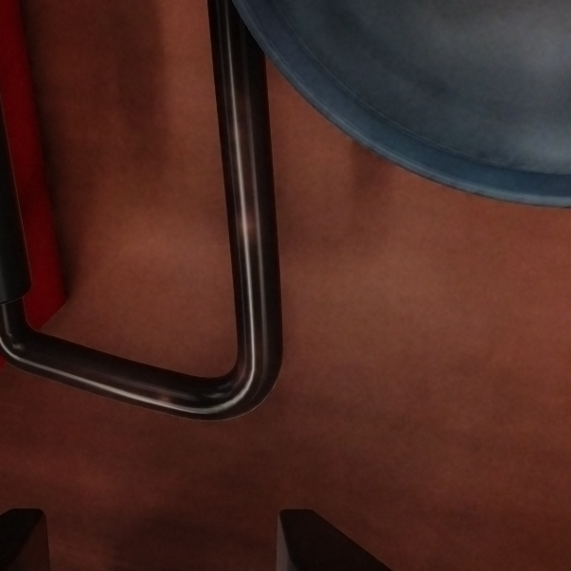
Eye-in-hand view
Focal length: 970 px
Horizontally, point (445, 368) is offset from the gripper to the right.
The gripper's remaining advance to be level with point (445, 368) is 0.084 m.
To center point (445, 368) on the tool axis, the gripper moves 0.054 m right and 0.023 m down.
